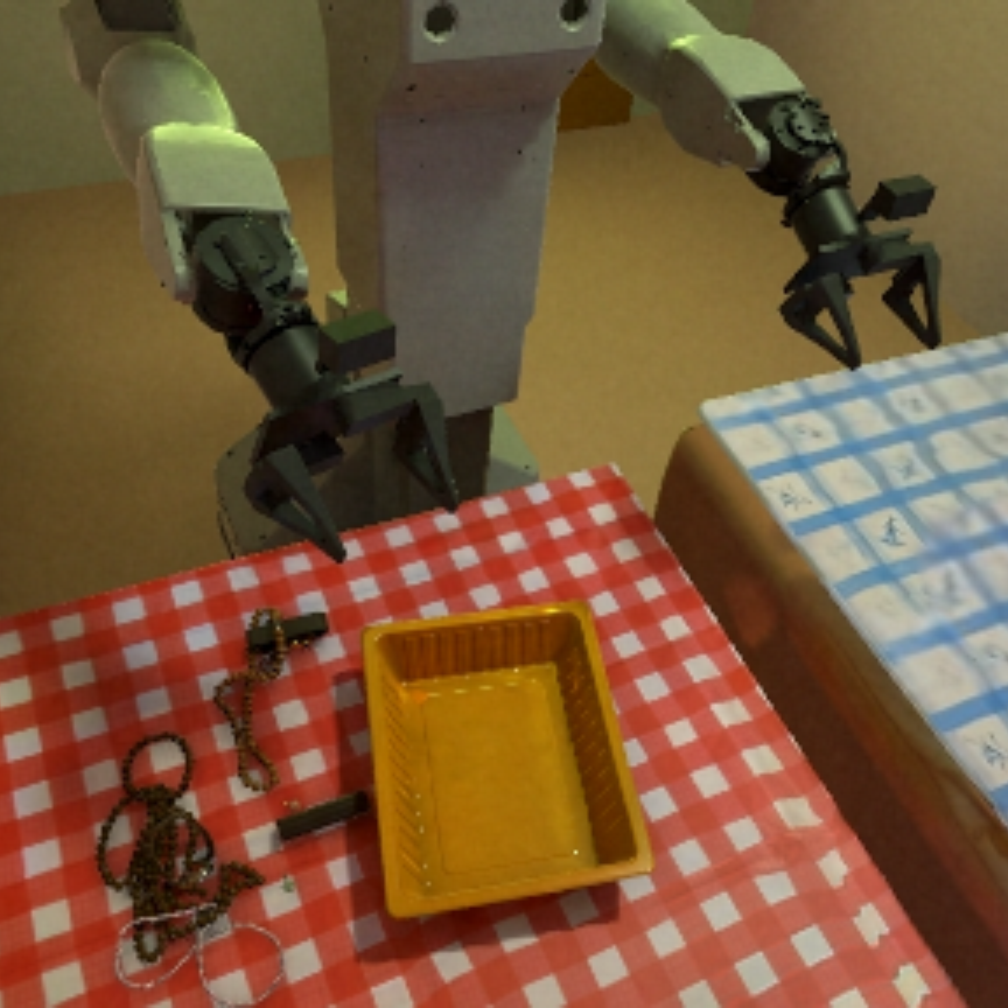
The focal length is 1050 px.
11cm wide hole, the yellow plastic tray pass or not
No
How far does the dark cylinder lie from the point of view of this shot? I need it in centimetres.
84.8cm
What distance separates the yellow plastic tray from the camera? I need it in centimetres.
92.5cm
